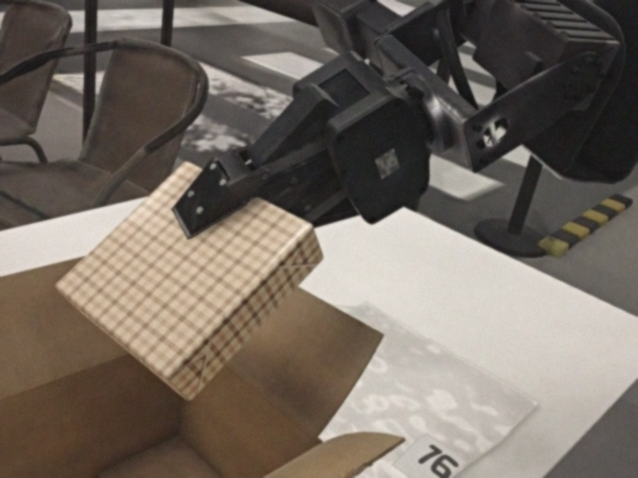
Prompt: From the bigger plaid box located at (136, 302), how far is the spot at (193, 363)? I need it in cm. Format: JSON
Response: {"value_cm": 4.8}

Prompt: depth check: the spot at (193, 363) beyond the spot at (578, 335)? Format: JSON
Response: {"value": false}

Prompt: The spot at (557, 17) vs the spot at (282, 10): is the first one nearer the camera? Format: JSON
Response: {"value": true}

Prompt: What is the distance between the camera and the bigger plaid box located at (136, 302)? I need it in cm. Format: JSON
Response: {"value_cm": 36.6}

